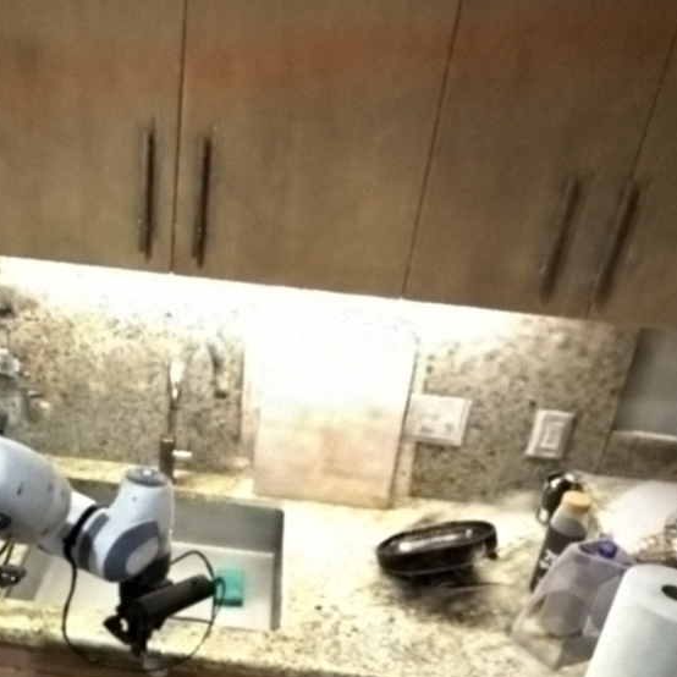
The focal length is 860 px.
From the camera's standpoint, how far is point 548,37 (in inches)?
53.80

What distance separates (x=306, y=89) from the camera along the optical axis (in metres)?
1.380

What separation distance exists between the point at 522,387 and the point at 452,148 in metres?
0.691

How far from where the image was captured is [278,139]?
1409 millimetres

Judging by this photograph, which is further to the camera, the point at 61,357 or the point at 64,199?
the point at 61,357

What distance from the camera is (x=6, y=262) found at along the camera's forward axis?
1.781 m

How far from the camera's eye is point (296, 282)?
151.0 cm

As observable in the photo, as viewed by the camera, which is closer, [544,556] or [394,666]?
[394,666]

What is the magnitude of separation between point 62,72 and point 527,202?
0.772 m

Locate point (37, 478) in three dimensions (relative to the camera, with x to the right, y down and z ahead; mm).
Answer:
(-336, 155, 911)

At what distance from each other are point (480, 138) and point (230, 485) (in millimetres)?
968

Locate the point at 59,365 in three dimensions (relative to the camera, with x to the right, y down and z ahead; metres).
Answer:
(-0.632, 0.061, 1.876)

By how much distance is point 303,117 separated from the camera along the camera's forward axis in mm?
1397

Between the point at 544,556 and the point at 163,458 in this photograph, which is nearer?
the point at 544,556

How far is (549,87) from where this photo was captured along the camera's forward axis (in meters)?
1.396

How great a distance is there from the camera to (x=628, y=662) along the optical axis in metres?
1.356

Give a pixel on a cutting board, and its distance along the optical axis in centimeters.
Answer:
(363,385), 189.1 centimeters

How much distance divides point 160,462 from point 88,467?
189 mm
